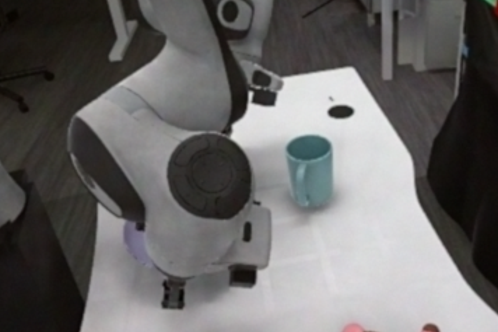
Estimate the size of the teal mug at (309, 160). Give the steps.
Physical span ≈ 11.7 cm
Endpoints: (308, 134), (311, 205)
Span in the image = √((311 − 308)² + (205 − 134)²) = 71 px
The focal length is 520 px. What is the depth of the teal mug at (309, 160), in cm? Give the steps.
Depth = focal length × physical span ÷ span in the image = 520 × 11.7 ÷ 71 = 85.7 cm
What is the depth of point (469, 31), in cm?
144.8
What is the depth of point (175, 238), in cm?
42.8
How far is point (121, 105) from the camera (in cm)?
44.8
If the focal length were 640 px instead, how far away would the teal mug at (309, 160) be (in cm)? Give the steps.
Depth = focal length × physical span ÷ span in the image = 640 × 11.7 ÷ 71 = 105.5 cm
